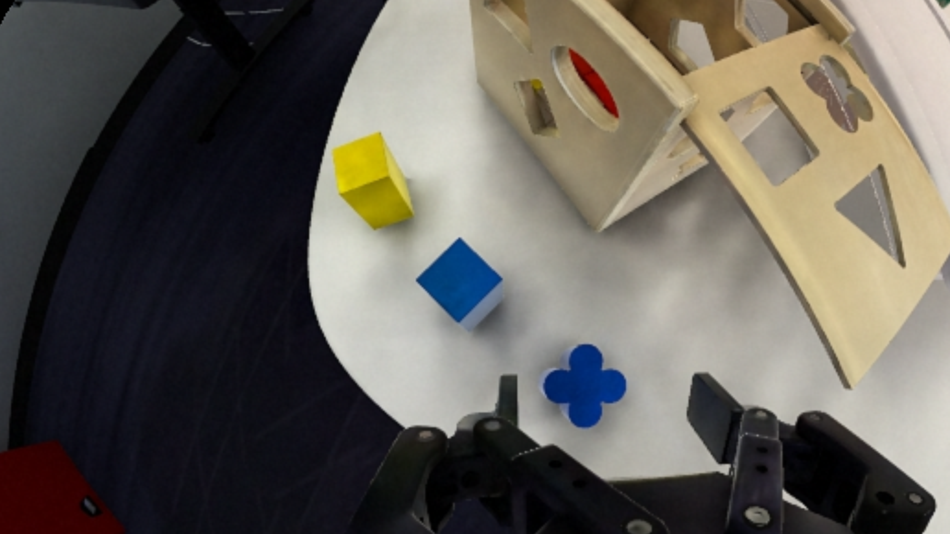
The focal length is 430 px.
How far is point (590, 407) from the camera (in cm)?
21.2
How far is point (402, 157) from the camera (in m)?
0.256
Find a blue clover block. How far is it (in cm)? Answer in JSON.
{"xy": [584, 398], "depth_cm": 21.2}
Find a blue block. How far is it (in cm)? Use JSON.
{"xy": [463, 293], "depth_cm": 19.3}
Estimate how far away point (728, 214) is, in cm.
26.9
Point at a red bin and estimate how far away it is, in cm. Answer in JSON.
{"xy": [92, 514], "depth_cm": 76.8}
